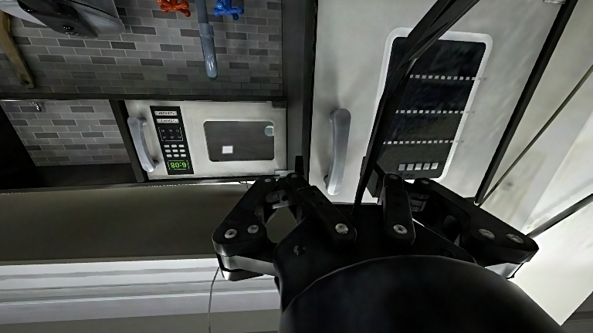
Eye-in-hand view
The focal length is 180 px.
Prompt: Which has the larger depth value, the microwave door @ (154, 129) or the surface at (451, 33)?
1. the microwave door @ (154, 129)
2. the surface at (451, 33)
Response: 1

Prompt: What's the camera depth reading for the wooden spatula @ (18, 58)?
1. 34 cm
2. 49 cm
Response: 1

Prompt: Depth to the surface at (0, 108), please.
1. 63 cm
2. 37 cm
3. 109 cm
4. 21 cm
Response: 2

